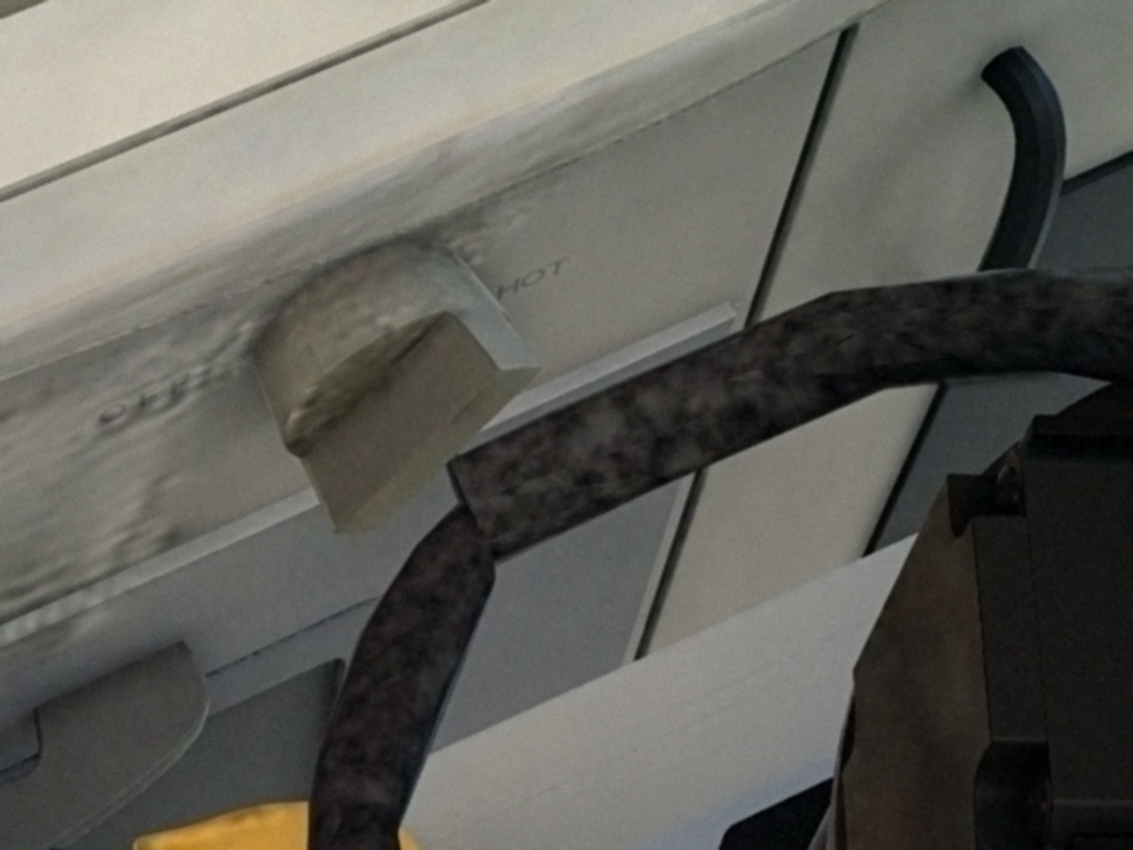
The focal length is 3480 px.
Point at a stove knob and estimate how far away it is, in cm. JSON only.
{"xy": [390, 385], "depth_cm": 53.2}
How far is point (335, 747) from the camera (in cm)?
29.0
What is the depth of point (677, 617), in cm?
76.3
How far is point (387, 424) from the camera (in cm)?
53.3
